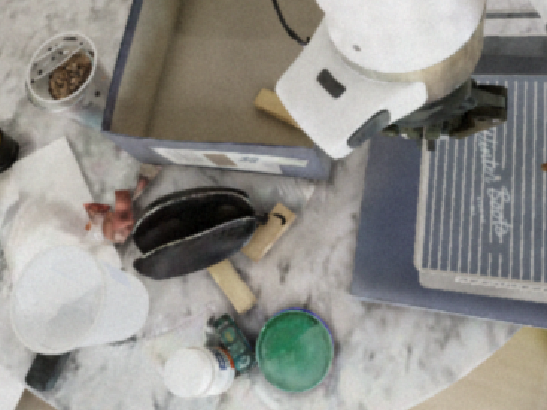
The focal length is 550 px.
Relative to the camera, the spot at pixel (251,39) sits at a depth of 30.4 inches.
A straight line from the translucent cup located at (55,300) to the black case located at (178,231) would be 6.5 inches long.
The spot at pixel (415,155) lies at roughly 25.5 inches from the camera.
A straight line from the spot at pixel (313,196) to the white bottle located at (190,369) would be 10.0 inches long.
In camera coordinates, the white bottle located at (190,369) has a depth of 22.9 inches.
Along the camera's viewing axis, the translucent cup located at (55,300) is 26.1 inches out.
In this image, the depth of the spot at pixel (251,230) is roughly 25.8 inches.
